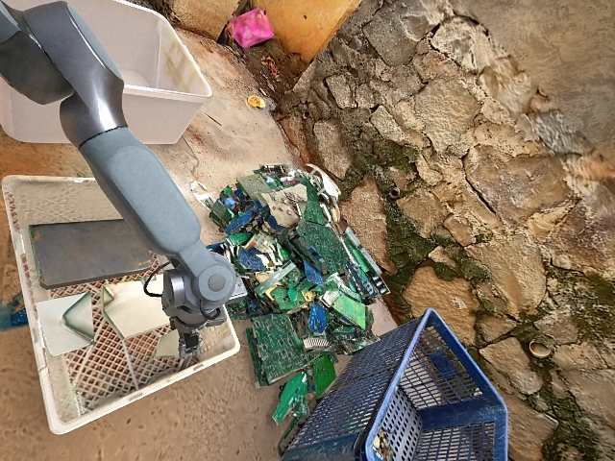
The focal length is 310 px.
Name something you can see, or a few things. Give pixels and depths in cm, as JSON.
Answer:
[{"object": "blue plastic crate", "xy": [363, 382], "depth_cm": 87.4}, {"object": "blue circuit board", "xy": [312, 273], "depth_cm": 97.9}, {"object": "piled circuit board", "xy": [282, 351], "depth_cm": 87.9}, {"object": "flat white plate", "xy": [69, 320], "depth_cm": 66.4}]

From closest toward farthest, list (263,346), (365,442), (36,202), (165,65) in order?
(365,442)
(36,202)
(263,346)
(165,65)

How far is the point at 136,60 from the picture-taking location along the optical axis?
116.7 centimetres

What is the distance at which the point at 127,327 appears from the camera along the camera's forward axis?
0.708 m

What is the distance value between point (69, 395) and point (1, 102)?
691mm

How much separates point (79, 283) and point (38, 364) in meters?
0.271

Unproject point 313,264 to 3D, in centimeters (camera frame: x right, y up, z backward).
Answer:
(2.1, -11.4, -102.8)

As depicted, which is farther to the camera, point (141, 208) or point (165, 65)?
point (165, 65)

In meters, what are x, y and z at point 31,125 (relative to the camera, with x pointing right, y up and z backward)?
(-0.701, 0.267, -0.783)

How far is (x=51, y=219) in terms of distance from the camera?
2.353 feet

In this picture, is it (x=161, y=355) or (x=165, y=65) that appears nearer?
(x=161, y=355)

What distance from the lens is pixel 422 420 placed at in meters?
1.175

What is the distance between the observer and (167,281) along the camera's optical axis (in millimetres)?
451

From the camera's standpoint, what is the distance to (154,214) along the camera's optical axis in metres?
0.414

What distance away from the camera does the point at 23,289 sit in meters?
0.512

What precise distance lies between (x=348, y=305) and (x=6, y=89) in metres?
1.071

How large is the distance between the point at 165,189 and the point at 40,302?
47.7 centimetres

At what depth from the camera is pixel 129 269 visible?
2.548ft
